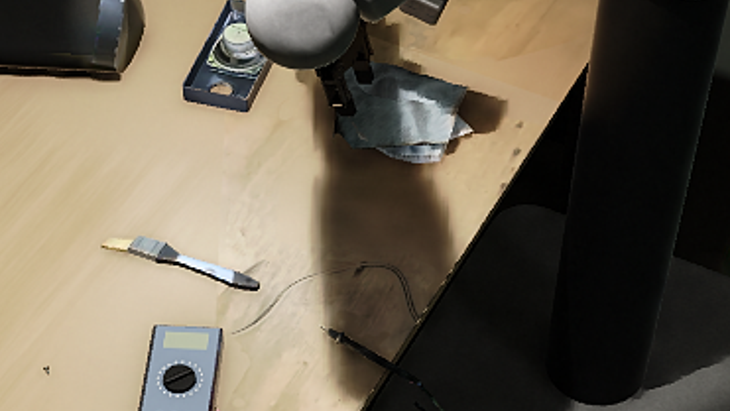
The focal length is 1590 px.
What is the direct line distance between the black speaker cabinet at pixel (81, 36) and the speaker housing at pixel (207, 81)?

0.15 meters.

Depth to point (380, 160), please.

1.71 meters.

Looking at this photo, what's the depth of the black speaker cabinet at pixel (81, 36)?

1.77 meters.

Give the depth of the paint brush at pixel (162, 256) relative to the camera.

1.60 meters.

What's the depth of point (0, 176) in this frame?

1.69 meters.

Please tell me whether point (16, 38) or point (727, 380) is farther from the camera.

Point (727, 380).

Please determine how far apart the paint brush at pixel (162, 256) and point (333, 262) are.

0.17 meters.

